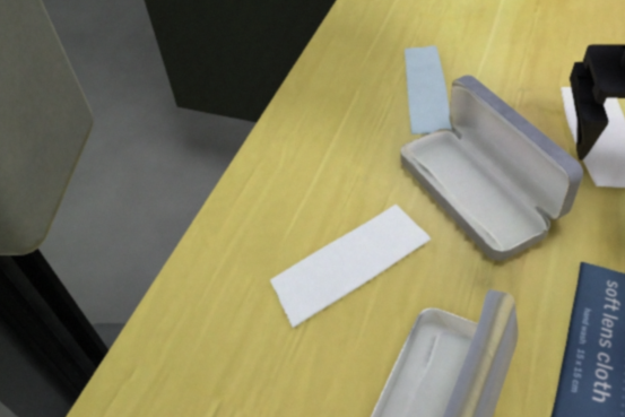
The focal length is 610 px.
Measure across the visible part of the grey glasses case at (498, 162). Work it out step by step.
Physical size ~ 10.5 cm
Opposite edges: (453, 217), (530, 123)
Size in pixels = sqrt((530 - 453)**2 + (217 - 123)**2) = 122 px
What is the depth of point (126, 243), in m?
1.544
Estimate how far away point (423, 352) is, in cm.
47.9
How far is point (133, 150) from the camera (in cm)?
176.6
